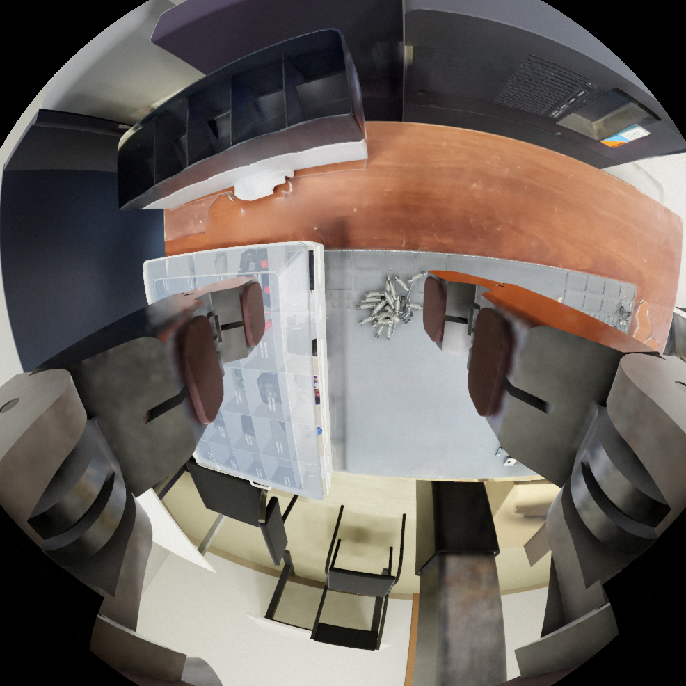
i need the depth for the chair at 358,585 The camera is 1120 mm from the chair at 358,585.
Estimate the true distance between the chair at 358,585 and the white paper at 245,187. Around 1777 mm, point to point.
Is the white paper at 245,187 nearer the camera than point 250,492 is? True or false? true
Please identify which of point 55,257 and point 325,636 is nearest the camera. The closer one is point 55,257.
Estimate the true distance between point 250,492 and point 325,636. About 1165 mm.
How far is point 433,509 from where the picture was taken? Close to 474 mm.
